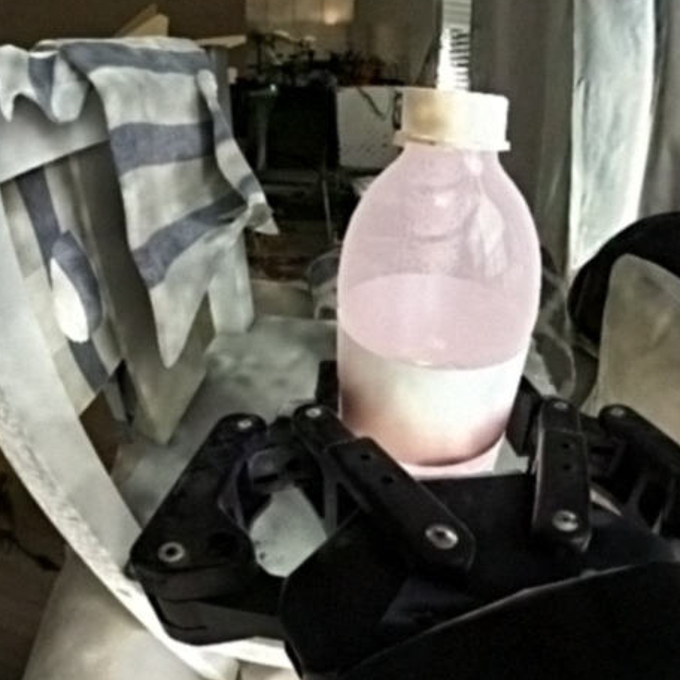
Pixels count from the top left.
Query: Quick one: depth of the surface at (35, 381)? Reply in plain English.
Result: The distance from the camera to the surface at (35, 381) is 14.3 cm.
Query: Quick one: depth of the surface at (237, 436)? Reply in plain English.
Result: The distance from the camera to the surface at (237, 436) is 11.0 cm.
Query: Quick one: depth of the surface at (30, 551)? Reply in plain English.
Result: The distance from the camera to the surface at (30, 551) is 89.1 cm.
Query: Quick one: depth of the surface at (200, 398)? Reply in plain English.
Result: The distance from the camera to the surface at (200, 398) is 31.2 cm.
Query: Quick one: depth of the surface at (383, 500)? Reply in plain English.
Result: The distance from the camera to the surface at (383, 500) is 8.1 cm.
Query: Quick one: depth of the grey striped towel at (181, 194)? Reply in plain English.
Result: The distance from the camera to the grey striped towel at (181, 194) is 22.6 cm.
